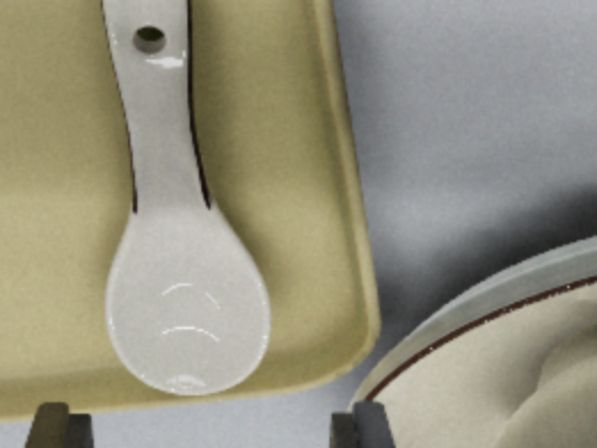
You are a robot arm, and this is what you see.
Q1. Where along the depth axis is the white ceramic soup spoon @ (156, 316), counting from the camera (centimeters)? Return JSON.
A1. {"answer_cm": 26.2}

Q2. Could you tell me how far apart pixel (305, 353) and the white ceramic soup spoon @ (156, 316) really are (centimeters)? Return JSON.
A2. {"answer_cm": 5.0}

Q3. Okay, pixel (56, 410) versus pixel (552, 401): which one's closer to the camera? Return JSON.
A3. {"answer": "pixel (56, 410)"}

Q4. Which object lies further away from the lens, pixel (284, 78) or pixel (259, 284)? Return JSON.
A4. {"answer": "pixel (259, 284)"}

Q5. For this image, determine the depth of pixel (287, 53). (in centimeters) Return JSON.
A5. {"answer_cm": 20.3}

